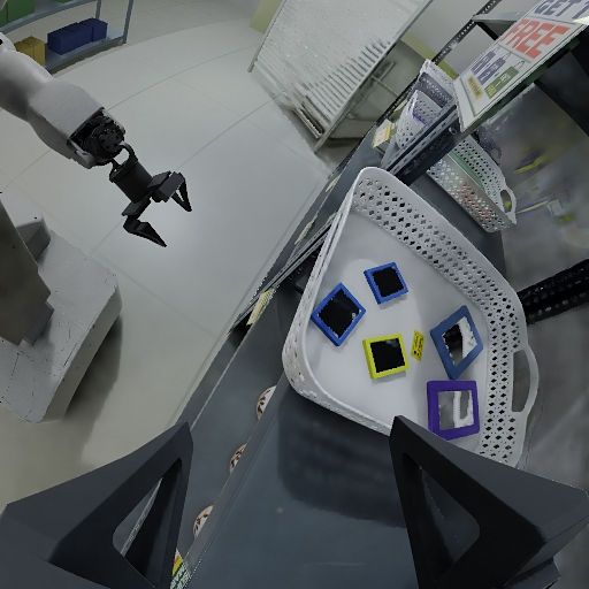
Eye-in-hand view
Hey, which is nearer the camera, the small yellow mirror at (377, 352) or the point at (105, 430)? Answer in a sentence.

Comparing how far the small yellow mirror at (377, 352) and the point at (105, 430) are from the camera, the nearer is the small yellow mirror at (377, 352).

what is distance of the large purple mirror at (449, 405) to the camera
Answer in a sentence.

From the viewpoint of this photo, the large purple mirror at (449, 405) is 316 mm away.

In this image, is the white basket at (364, 244) over 500 mm away from the camera? Write 1 for yes and 0 for no.

0

what depth is the large blue mirror at (454, 350) at
Answer in a sentence.

The large blue mirror at (454, 350) appears at a camera distance of 354 mm.

Give me the depth of the offer sign at (476, 94). Answer in a sentence.

Judging by eye, the offer sign at (476, 94) is 241 mm from the camera.

Tell me which of the point at (78, 449) and the point at (486, 366) sits nearer to the lens. Answer in a sentence.

Checking the point at (78, 449) against the point at (486, 366), the one with less depth is the point at (486, 366).

Give the depth of the point at (258, 330) relative to the camera. Answer in a sentence.

The camera is separated from the point at (258, 330) by 675 mm.

